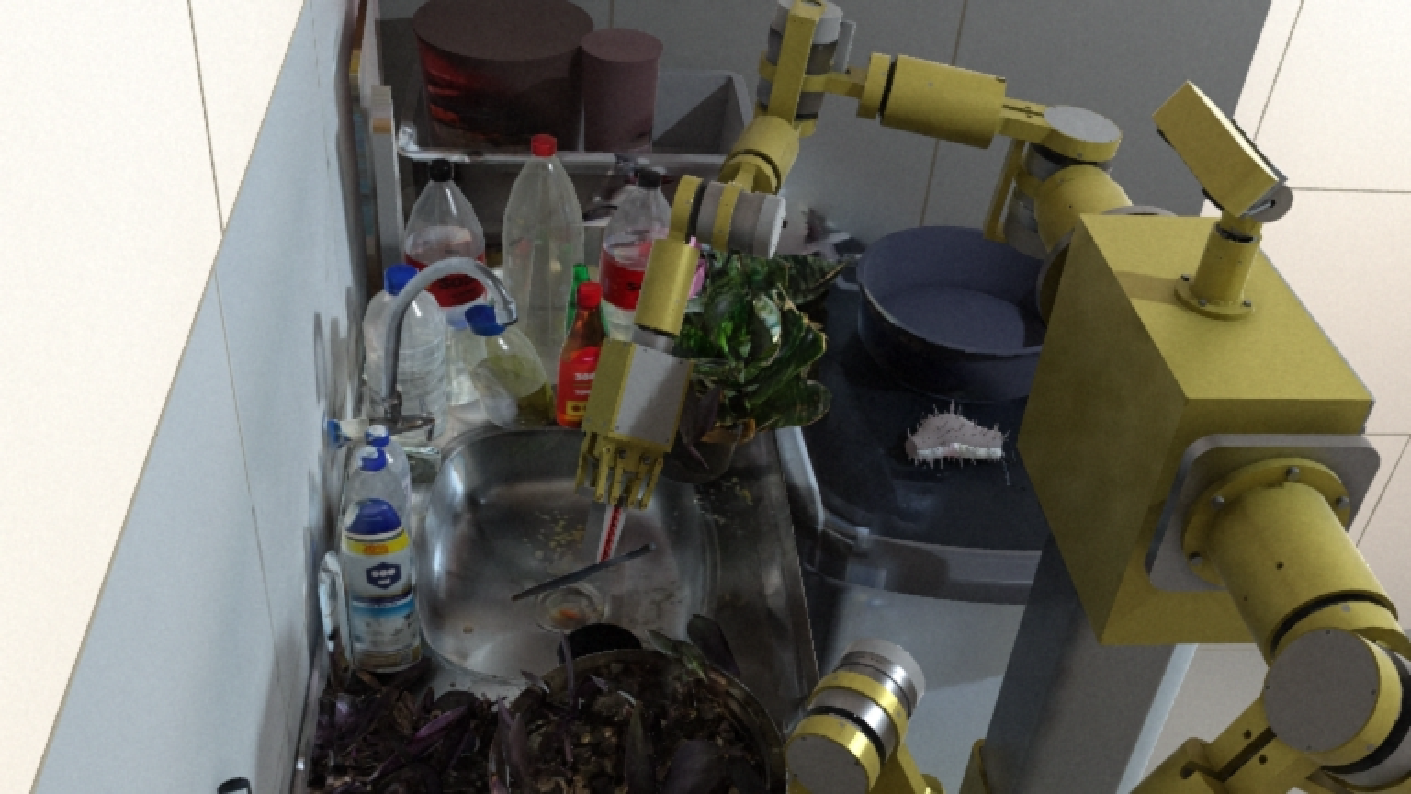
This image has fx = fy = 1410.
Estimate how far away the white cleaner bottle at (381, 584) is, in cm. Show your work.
Actual size ≈ 6.2 cm
Edge pixels: (349, 588), (411, 581)
Apparent size = sqrt((411 - 349)^2 + (588 - 581)^2) = 62 px
Distance from the camera = focal length * actual size / apparent size = 1410 * 6.2 / 62 = 141.0 cm
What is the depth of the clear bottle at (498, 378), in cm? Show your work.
Actual size ≈ 9.2 cm
Edge pixels: (474, 388), (541, 362)
Apparent size = sqrt((541 - 474)^2 + (388 - 362)^2) = 72 px
Distance from the camera = focal length * actual size / apparent size = 1410 * 9.2 / 72 = 180.2 cm
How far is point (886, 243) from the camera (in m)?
2.194
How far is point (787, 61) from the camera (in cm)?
155.2
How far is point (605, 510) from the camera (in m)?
1.371
